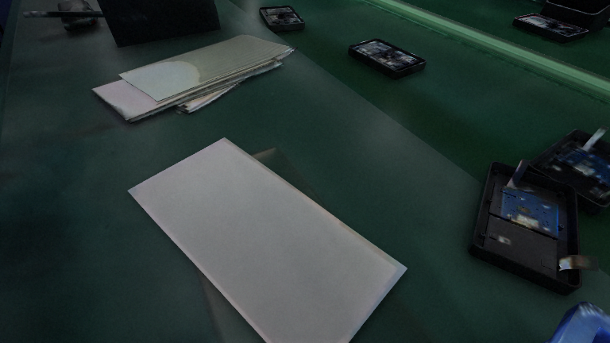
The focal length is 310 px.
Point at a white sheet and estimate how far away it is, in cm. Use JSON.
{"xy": [280, 273], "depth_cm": 24.5}
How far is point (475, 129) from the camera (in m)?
0.413
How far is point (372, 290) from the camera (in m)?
0.236
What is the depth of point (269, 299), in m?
0.229
